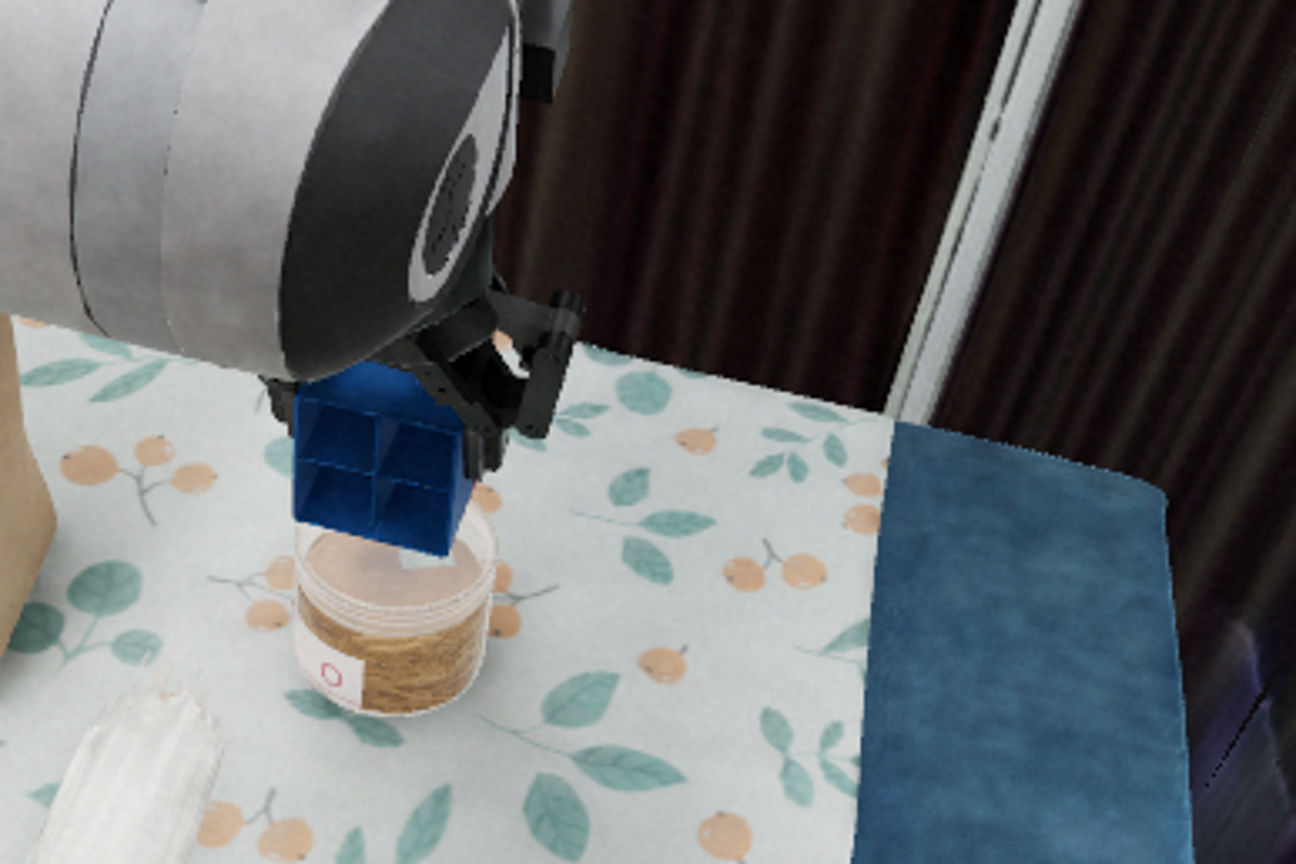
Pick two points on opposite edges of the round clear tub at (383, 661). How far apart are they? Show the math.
Physical size ~ 7.8 cm
Edge pixels: (294, 642), (481, 658)
Size in pixels = sqrt((481 - 294)**2 + (658 - 642)**2) = 188 px
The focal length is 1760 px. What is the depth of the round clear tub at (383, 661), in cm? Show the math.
Distance from the camera = focal length * physical size / size in pixels = 1760 * 7.8 / 188 = 73.0 cm
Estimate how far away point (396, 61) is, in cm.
36.4
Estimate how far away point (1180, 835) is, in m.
0.77
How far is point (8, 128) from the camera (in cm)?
35.6
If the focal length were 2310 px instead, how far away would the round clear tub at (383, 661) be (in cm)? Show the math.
Distance from the camera = focal length * physical size / size in pixels = 2310 * 7.8 / 188 = 95.8 cm
